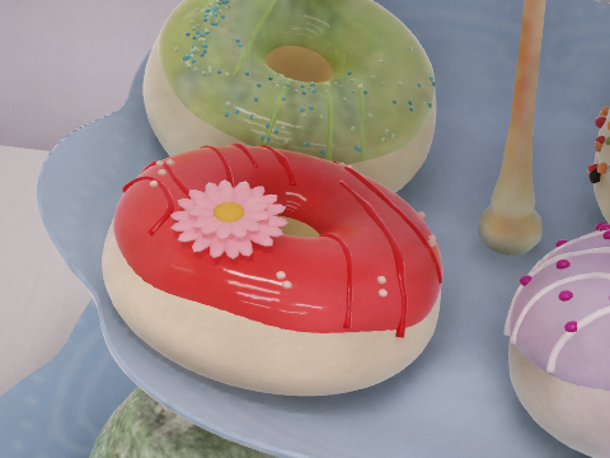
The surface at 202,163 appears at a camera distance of 0.300 m.
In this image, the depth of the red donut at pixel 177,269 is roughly 0.272 m.
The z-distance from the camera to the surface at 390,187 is 0.343 m.
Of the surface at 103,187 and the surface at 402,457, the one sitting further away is the surface at 103,187.
